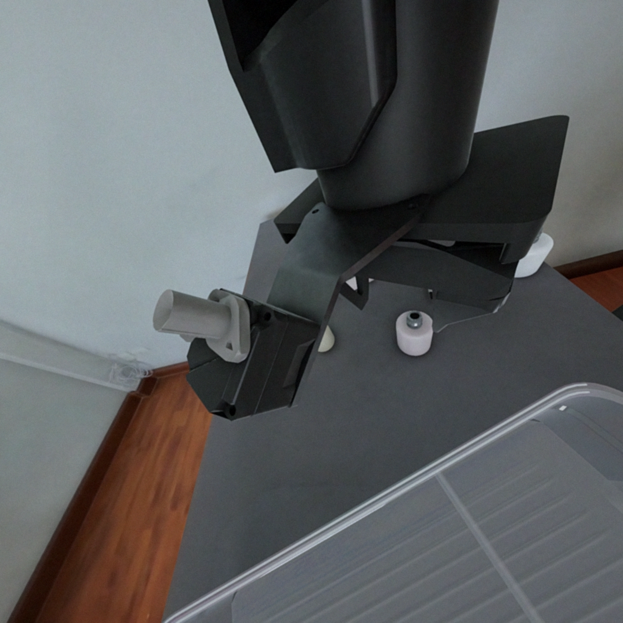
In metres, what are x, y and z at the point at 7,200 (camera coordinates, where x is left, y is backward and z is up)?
(0.824, -0.528, 0.300)

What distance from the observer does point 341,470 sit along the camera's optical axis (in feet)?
0.542

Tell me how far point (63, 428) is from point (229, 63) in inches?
68.97

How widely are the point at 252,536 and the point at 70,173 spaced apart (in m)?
0.835

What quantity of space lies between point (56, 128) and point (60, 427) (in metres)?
1.393

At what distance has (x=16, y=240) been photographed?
0.615m

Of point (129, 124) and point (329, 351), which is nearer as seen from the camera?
point (329, 351)

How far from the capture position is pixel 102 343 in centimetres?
109.2

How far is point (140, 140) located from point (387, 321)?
0.664 m

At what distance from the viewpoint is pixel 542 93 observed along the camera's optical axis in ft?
1.375

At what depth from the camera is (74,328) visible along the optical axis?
0.972 metres

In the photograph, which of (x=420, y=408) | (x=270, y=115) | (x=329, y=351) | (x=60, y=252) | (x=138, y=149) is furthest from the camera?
(x=60, y=252)

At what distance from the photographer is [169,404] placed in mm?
1267

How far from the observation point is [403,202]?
65 millimetres

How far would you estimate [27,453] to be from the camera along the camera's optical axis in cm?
91.2

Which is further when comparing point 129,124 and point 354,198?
point 129,124

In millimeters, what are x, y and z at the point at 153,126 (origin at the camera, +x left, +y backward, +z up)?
(348, -431, 407)
